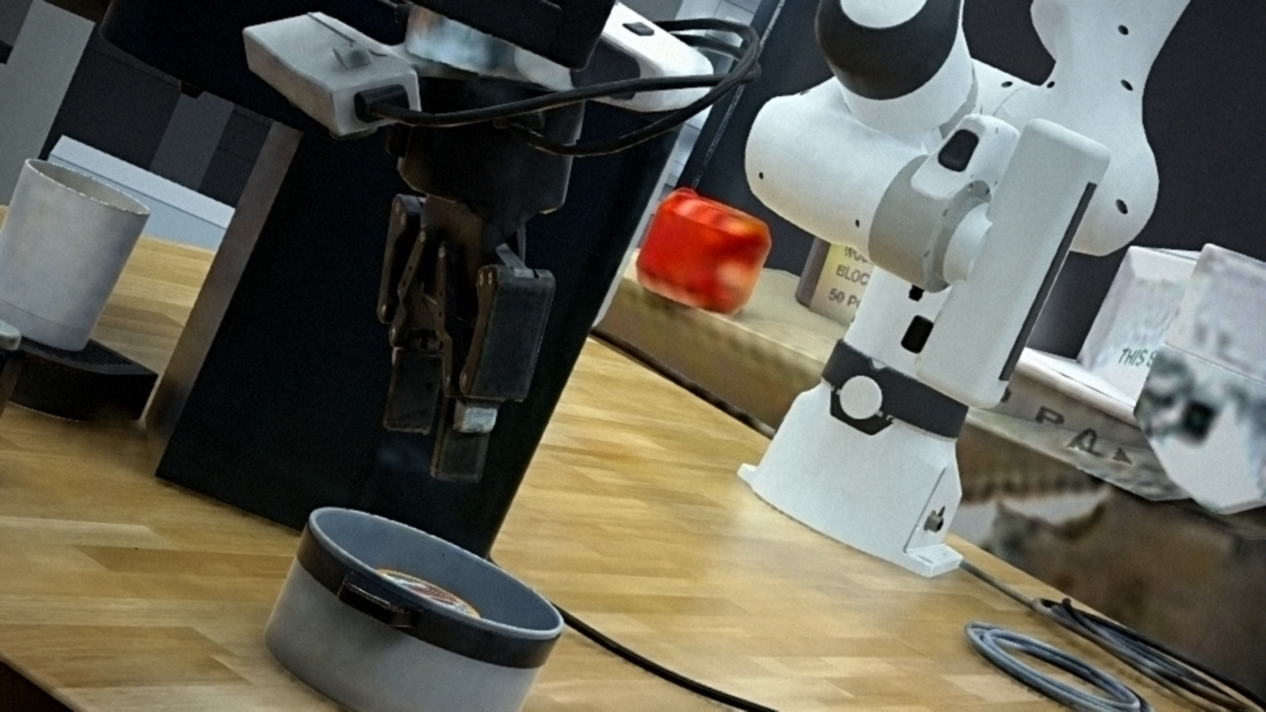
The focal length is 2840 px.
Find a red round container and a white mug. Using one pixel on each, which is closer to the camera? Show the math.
Red round container: at (720, 271), depth ≈ 277.1 cm
White mug: at (51, 291), depth ≈ 150.4 cm
Depths: 150.4 < 277.1
Answer: white mug
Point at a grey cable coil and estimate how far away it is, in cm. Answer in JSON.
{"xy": [1067, 697], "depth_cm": 197.7}
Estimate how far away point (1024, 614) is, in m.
2.300
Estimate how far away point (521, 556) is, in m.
1.677
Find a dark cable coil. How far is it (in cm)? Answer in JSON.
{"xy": [1120, 649], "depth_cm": 223.6}
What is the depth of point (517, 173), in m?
1.209
